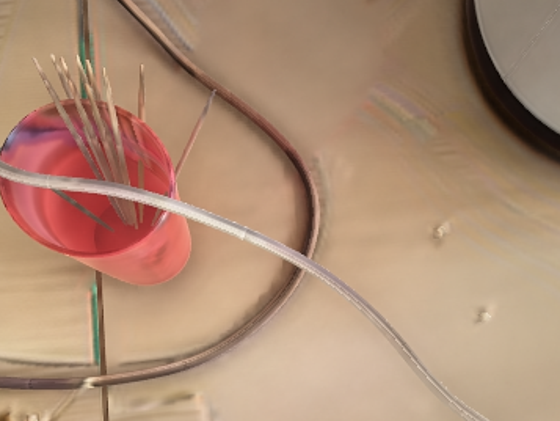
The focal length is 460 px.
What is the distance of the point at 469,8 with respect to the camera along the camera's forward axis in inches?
10.14

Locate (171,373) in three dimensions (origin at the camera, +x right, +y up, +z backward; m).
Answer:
(-0.046, -0.071, -0.185)

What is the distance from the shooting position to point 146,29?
0.25 metres

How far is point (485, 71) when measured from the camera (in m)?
0.24

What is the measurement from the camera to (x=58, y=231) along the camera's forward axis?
0.17 meters

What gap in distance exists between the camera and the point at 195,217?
14.2cm

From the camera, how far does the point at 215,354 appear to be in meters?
0.19

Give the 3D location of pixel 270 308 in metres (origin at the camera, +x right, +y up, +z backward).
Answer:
(-0.004, -0.045, -0.196)

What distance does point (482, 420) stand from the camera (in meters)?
0.13

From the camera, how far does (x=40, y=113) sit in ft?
0.51

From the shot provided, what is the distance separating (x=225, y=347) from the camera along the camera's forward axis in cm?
18.9
